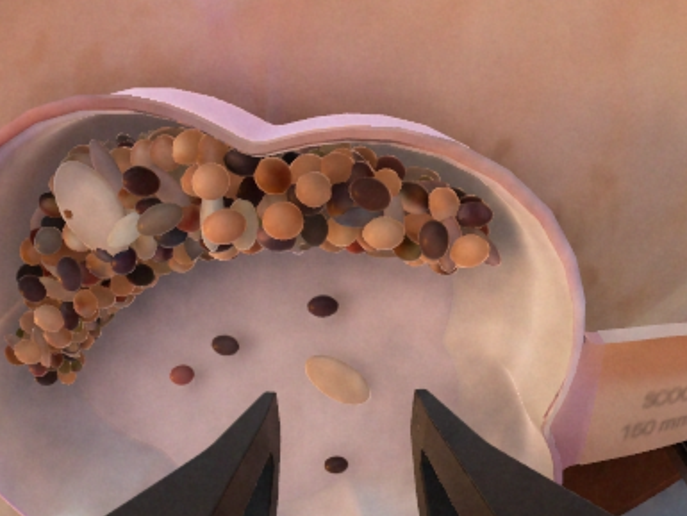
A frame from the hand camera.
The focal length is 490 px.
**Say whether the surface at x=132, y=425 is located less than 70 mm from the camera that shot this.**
no

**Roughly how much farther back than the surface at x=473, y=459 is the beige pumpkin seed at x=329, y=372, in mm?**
around 49 mm

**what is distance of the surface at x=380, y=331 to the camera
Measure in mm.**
around 118 mm

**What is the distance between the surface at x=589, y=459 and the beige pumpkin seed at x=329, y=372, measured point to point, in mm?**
around 66 mm

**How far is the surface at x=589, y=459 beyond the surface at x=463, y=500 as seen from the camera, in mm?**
around 21 mm

